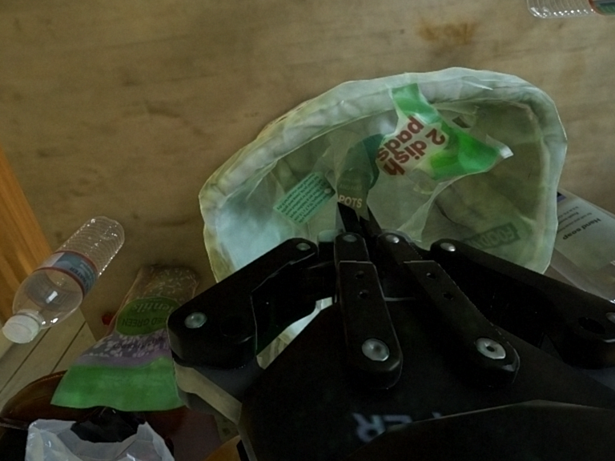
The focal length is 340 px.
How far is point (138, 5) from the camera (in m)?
0.388
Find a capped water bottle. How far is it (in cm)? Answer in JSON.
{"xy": [103, 240], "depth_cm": 45.0}
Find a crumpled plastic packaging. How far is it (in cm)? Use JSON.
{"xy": [396, 171], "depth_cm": 17.9}
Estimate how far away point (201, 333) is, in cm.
8.3
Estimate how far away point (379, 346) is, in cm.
7.5
